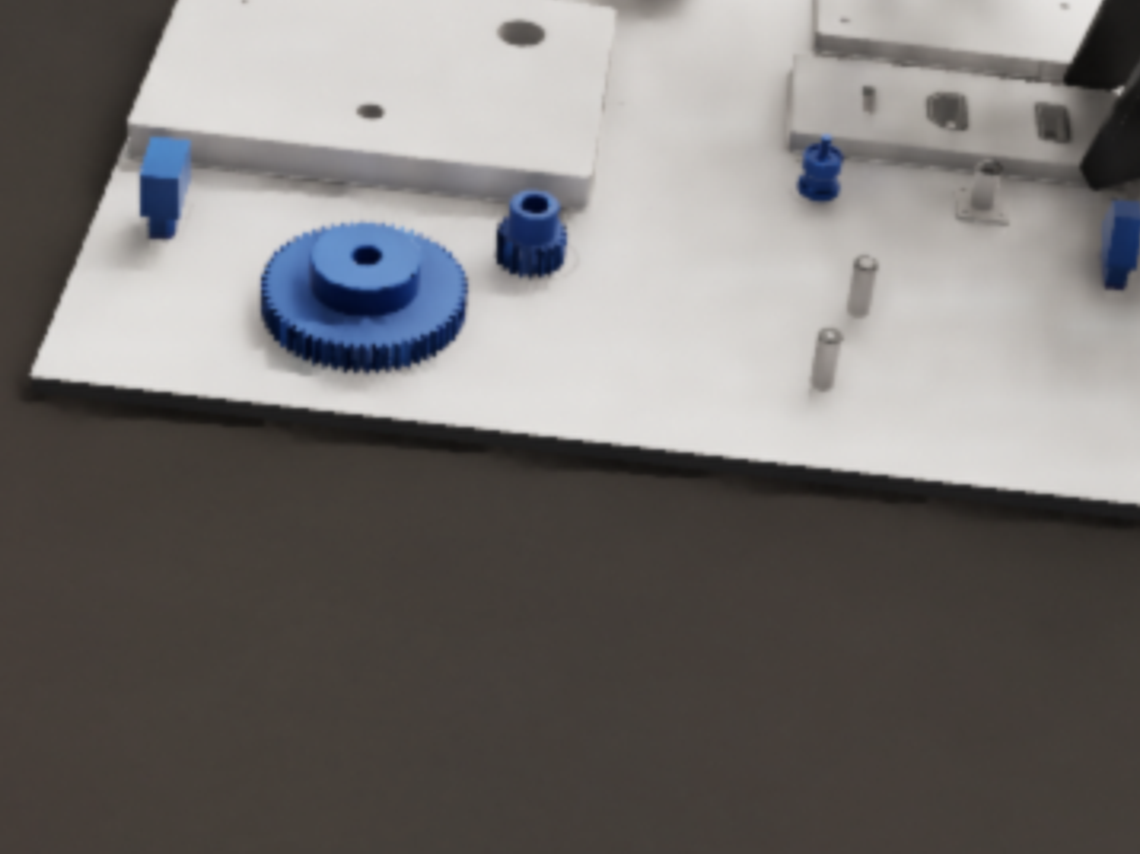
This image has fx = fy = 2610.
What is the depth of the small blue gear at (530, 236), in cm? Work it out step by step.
Real size ≈ 2.8 cm
Opposite edges: (530, 191), (530, 280)
Size in the image = 280 − 191 = 89 px
Distance = focal length × real size / size in the image = 2610 × 2.8 / 89 = 82.1 cm
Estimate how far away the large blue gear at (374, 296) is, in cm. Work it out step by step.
Real size ≈ 6.2 cm
Opposite edges: (261, 296), (468, 296)
Size in the image = 468 − 261 = 207 px
Distance = focal length × real size / size in the image = 2610 × 6.2 / 207 = 78.2 cm
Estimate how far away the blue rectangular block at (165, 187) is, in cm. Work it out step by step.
Real size ≈ 3.3 cm
Opposite edges: (165, 137), (165, 242)
Size in the image = 242 − 137 = 105 px
Distance = focal length × real size / size in the image = 2610 × 3.3 / 105 = 82.0 cm
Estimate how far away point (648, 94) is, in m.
0.909
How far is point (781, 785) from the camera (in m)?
0.667
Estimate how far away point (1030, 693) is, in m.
0.703
